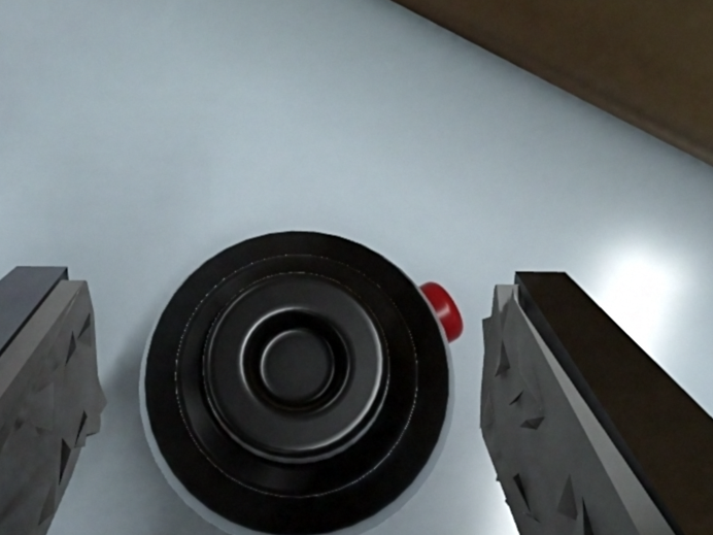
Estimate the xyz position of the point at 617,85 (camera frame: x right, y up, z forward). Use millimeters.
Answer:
(49, 34, 154)

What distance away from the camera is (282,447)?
0.263ft

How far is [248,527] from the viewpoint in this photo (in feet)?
0.30

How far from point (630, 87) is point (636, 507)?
12.5cm

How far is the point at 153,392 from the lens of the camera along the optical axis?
0.304 feet

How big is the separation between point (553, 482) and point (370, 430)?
37 mm

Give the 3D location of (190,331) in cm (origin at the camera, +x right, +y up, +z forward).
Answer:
(-1.9, -0.7, 9.0)

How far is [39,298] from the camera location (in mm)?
62

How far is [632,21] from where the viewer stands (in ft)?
0.44

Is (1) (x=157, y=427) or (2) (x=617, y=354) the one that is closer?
(2) (x=617, y=354)

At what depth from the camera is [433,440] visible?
9.4cm

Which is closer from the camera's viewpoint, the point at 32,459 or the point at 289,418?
the point at 32,459

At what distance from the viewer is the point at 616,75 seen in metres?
0.15

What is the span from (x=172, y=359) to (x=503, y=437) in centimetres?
4.2

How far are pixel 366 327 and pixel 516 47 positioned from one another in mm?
96

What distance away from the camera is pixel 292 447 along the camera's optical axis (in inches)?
3.16

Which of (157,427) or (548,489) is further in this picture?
(157,427)

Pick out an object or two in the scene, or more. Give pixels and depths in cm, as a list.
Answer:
- small black flashlight (318, 357): 8.6 cm
